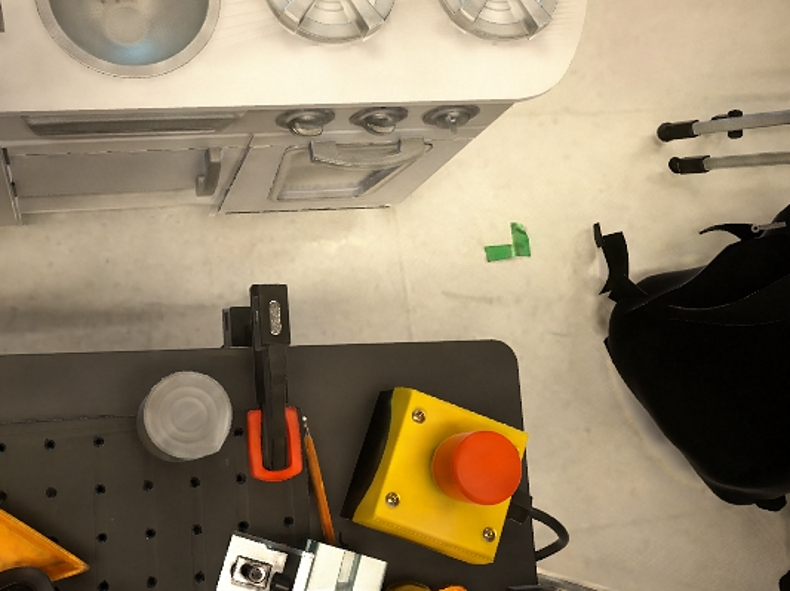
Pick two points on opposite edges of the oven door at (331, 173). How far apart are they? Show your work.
Real span ≈ 24.7 cm
Edge pixels: (234, 178), (440, 168)
Span in pixels = sqrt((440 - 234)^2 + (178 - 168)^2) = 206 px
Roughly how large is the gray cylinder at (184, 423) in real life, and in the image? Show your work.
Real span ≈ 4.3 cm
Edge pixels: (184, 372), (184, 460)
Span in pixels = 460 - 372 = 88 px
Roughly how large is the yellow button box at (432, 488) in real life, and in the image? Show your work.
Real span ≈ 7.8 cm
Edge pixels: (414, 543), (459, 407)
Span in pixels = sqrt((459 - 414)^2 + (543 - 407)^2) = 143 px
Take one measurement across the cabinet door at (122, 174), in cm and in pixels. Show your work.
Real span ≈ 22.4 cm
Edge pixels: (13, 179), (220, 171)
Span in pixels = sqrt((220 - 13)^2 + (179 - 171)^2) = 207 px
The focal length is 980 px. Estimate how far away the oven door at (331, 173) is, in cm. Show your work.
Depth = focal length * real span / span in pixels = 980 * 24.7 / 206 = 117.5 cm
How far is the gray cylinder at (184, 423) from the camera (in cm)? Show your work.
Depth = focal length * real span / span in pixels = 980 * 4.3 / 88 = 47.9 cm
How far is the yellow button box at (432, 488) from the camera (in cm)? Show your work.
Depth = focal length * real span / span in pixels = 980 * 7.8 / 143 = 53.5 cm
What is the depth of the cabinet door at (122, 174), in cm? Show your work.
Depth = focal length * real span / span in pixels = 980 * 22.4 / 207 = 106.0 cm
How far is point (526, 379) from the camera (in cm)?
137.9
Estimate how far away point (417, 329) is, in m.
1.356
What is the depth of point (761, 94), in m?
1.557
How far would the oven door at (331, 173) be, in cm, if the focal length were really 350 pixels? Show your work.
Depth = focal length * real span / span in pixels = 350 * 24.7 / 206 = 42.0 cm
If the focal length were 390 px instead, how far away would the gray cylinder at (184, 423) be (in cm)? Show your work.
Depth = focal length * real span / span in pixels = 390 * 4.3 / 88 = 19.1 cm
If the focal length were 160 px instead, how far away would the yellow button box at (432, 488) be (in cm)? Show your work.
Depth = focal length * real span / span in pixels = 160 * 7.8 / 143 = 8.7 cm
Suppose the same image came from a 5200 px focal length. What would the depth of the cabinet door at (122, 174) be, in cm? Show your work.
Depth = focal length * real span / span in pixels = 5200 * 22.4 / 207 = 562.7 cm
